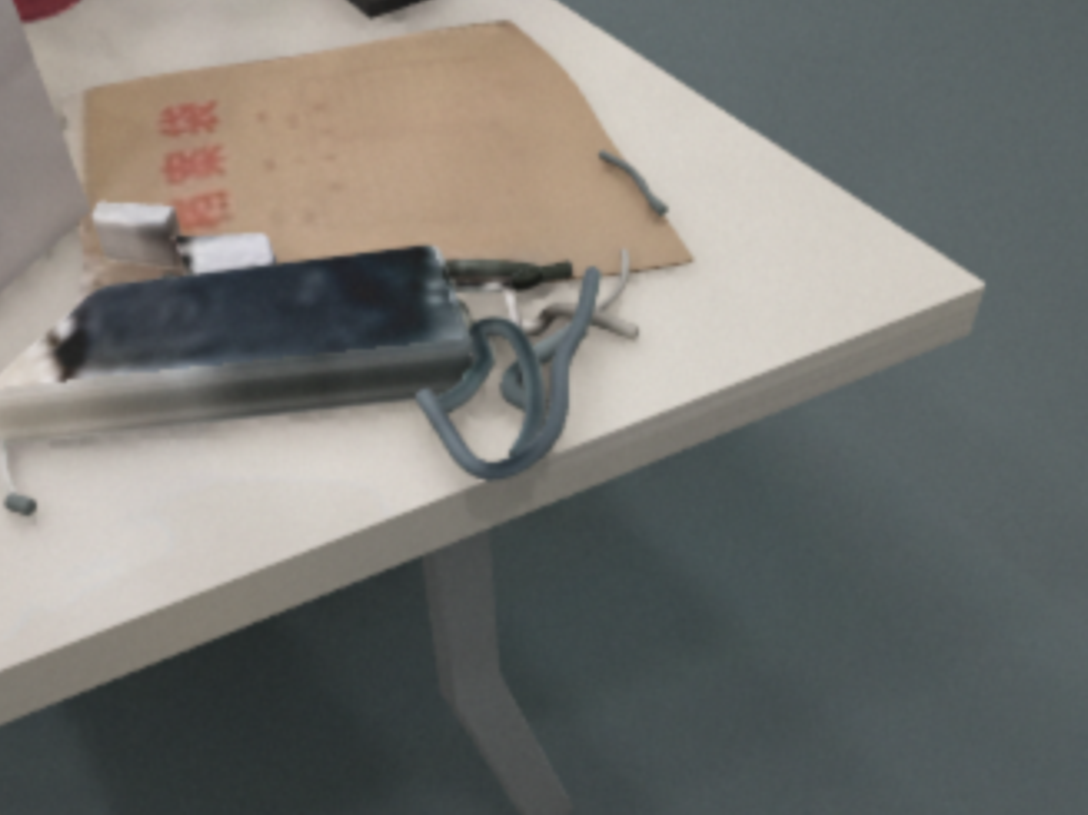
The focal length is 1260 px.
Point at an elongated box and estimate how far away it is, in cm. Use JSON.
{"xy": [64, 380], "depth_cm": 66.3}
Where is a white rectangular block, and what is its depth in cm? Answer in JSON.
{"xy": [134, 221], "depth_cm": 76.0}
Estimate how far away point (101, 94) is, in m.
0.914
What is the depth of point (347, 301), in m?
0.702
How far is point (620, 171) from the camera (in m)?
0.840
